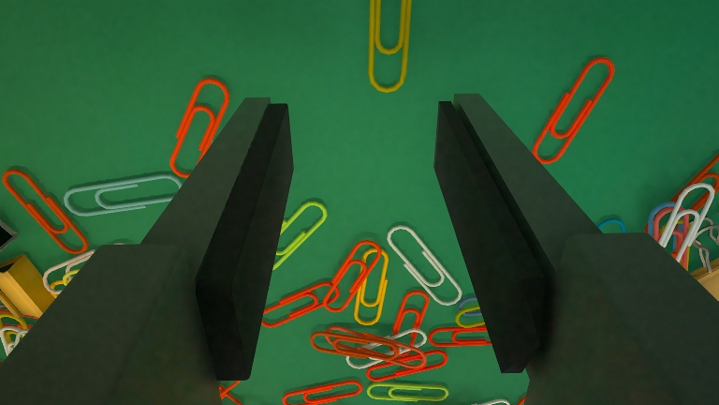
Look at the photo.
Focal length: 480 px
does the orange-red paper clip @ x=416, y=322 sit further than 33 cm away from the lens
no
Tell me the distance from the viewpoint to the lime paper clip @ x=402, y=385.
16.1 cm from the camera.
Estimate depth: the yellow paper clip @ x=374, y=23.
The depth is 10.3 cm.
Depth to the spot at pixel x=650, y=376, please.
2.8 cm, roughly.
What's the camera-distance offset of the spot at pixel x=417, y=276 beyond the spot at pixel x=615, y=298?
I'd say 10.6 cm.
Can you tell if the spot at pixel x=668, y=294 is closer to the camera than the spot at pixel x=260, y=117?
yes
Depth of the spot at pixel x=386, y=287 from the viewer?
That's 14.0 cm.
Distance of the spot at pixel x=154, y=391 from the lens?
3.2 cm, roughly.
